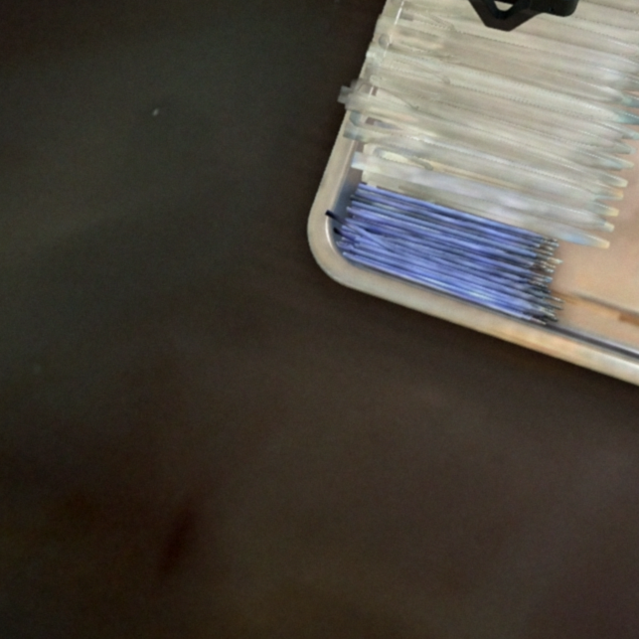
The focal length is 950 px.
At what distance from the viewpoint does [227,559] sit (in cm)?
50.3

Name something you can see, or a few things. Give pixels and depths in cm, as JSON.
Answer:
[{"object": "translucent plastic tube", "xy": [434, 2], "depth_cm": 52.7}]

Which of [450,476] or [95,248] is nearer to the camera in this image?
[450,476]

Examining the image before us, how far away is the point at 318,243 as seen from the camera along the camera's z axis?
20.25 inches

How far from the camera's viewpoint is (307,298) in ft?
1.751

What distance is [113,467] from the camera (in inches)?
20.43

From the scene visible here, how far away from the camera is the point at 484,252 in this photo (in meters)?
0.520

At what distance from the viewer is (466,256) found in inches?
20.44

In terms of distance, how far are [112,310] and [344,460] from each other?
157 millimetres

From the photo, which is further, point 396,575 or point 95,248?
point 95,248

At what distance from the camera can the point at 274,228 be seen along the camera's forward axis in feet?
1.789

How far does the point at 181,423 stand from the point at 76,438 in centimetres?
5.9

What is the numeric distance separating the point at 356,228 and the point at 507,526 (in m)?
0.177

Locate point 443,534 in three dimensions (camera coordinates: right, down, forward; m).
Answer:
(0.065, 0.112, 0.497)

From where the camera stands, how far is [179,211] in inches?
21.74

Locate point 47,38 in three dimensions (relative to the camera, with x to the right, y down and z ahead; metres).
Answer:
(-0.169, -0.175, 0.586)

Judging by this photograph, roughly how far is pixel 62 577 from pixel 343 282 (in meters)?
0.218
